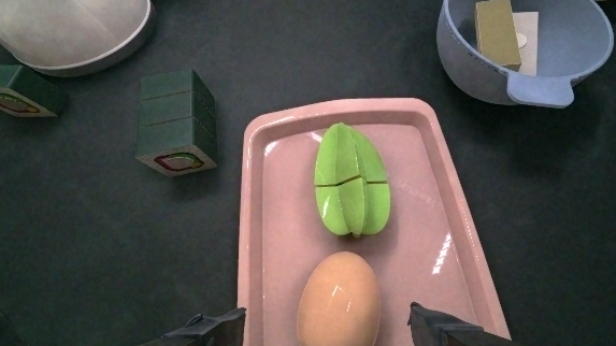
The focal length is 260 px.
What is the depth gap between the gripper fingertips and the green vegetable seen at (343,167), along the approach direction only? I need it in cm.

5.5 cm ahead.

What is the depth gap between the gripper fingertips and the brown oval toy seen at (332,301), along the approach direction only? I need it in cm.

1.7 cm ahead.

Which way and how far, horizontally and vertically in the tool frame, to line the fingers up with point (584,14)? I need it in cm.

You'd move 19.4 cm right and 16.7 cm up.

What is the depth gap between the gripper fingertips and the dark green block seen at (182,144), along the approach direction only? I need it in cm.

6.4 cm ahead.

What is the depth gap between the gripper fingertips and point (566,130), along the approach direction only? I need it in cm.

11.1 cm ahead.

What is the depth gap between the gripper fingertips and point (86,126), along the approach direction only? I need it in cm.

11.4 cm ahead.

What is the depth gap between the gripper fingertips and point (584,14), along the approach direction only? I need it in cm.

10.6 cm ahead.

